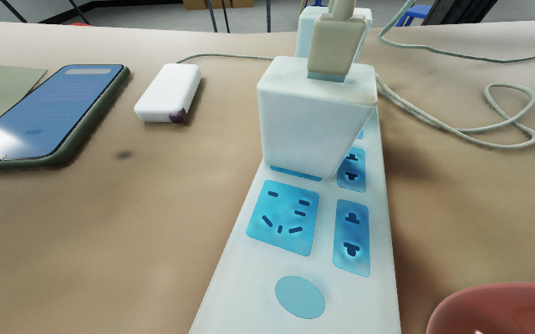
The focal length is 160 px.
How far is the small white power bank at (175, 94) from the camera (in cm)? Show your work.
Physical span ≈ 4.8 cm
Opposite edges: (150, 85), (191, 101)
Apparent span = √((191 − 150)² + (101 − 85)²) = 44 px
Distance = focal length × physical span ÷ apparent span = 160 × 4.8 ÷ 44 = 17.5 cm
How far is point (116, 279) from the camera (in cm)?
9.4
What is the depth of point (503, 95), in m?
0.186
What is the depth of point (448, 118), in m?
0.167
